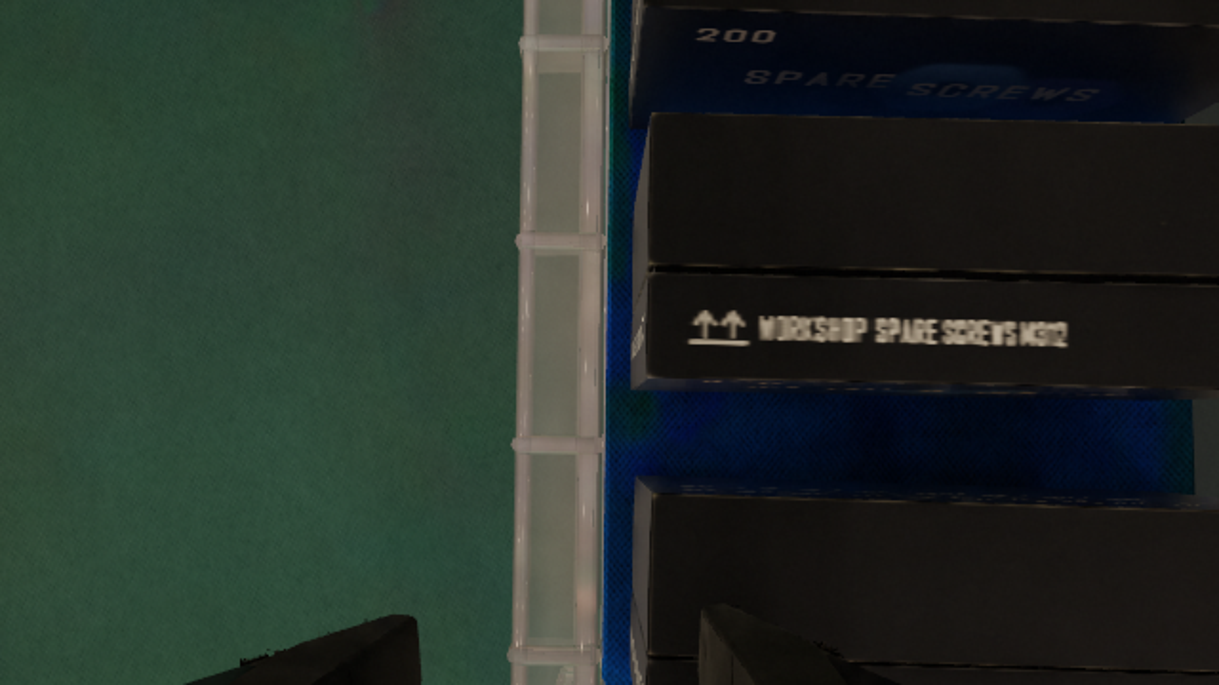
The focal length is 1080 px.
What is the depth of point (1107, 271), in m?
0.209
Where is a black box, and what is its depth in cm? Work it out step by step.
Pixel: (800, 181)
Edges: (925, 118), (925, 277)
Apparent size = 277 - 118 = 159 px
Actual size: about 3.1 cm
Distance from the camera = focal length * actual size / apparent size = 1080 * 3.1 / 159 = 21.1 cm
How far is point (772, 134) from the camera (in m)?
0.210
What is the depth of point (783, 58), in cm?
23.9
